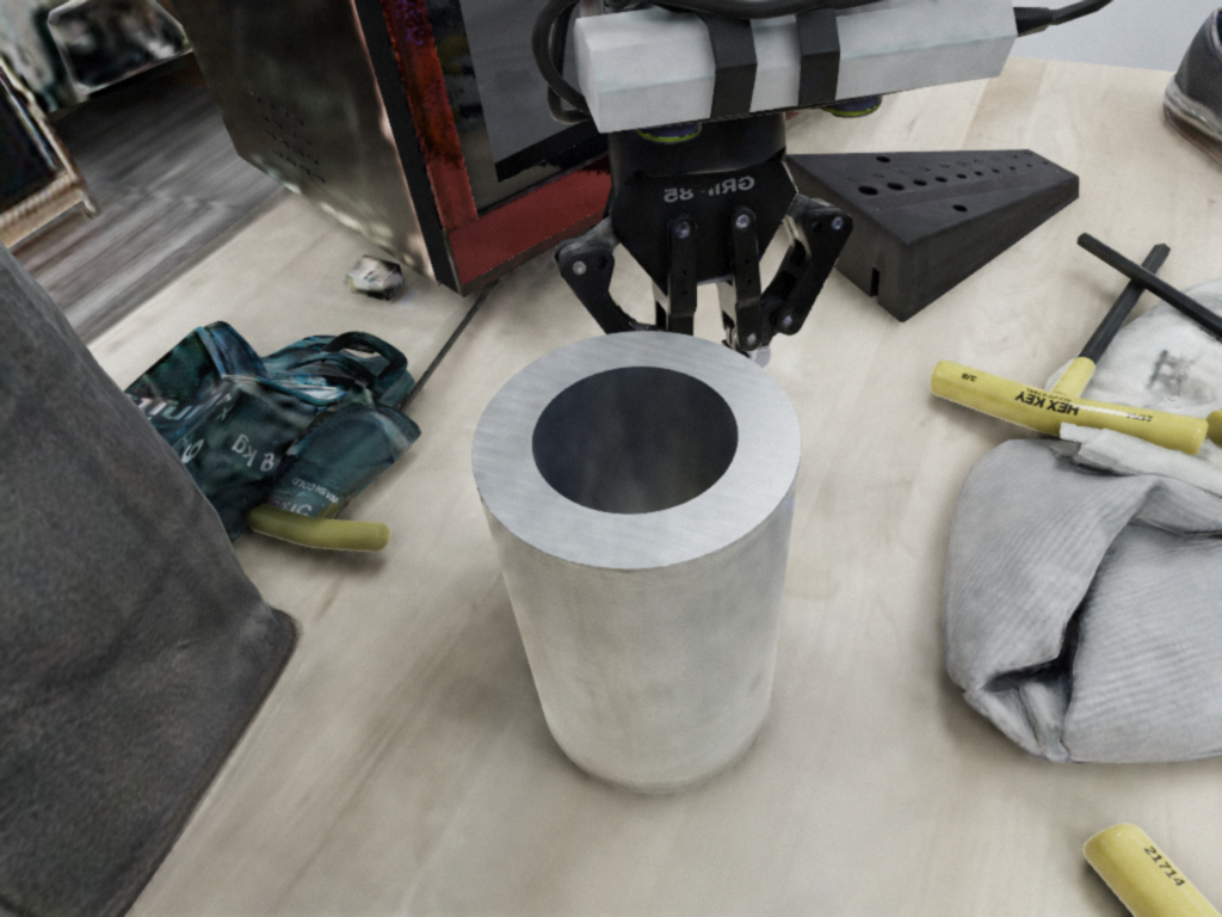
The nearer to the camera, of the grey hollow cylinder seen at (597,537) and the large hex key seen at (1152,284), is the grey hollow cylinder.
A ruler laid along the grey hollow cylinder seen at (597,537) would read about 17.5 centimeters.
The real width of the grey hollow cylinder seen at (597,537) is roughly 9.3 centimeters.
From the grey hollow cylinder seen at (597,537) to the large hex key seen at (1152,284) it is 42.9 centimeters.
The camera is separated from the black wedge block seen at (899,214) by 52.3 centimeters.
